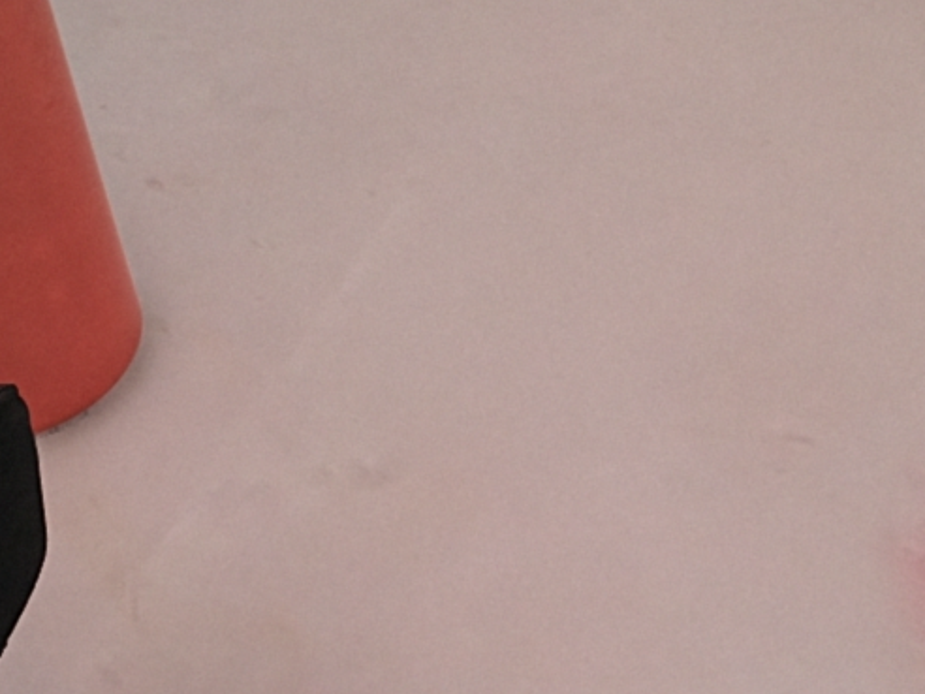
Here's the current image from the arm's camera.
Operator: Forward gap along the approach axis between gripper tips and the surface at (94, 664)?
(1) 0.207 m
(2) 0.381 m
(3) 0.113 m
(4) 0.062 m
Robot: (3) 0.113 m
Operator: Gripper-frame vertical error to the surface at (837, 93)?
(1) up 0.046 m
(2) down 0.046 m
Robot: (2) down 0.046 m
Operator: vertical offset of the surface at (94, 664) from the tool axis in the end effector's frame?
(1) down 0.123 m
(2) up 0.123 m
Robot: (1) down 0.123 m
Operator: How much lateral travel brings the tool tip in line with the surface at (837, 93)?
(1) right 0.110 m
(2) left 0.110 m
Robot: (1) right 0.110 m
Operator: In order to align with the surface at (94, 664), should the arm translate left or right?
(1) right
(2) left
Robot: (2) left
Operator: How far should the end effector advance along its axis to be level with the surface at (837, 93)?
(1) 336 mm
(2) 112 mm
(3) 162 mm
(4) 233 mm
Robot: (1) 336 mm
